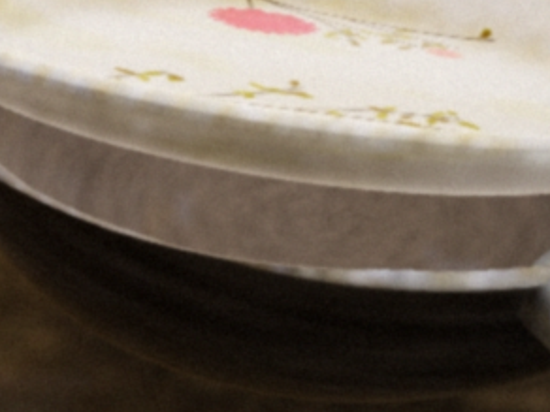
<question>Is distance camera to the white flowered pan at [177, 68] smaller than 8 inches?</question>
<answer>No.</answer>
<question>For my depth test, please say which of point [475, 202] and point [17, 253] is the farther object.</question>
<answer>Point [475, 202].</answer>
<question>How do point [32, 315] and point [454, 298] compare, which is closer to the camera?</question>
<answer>Point [454, 298].</answer>
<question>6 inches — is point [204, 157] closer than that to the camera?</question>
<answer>No.</answer>
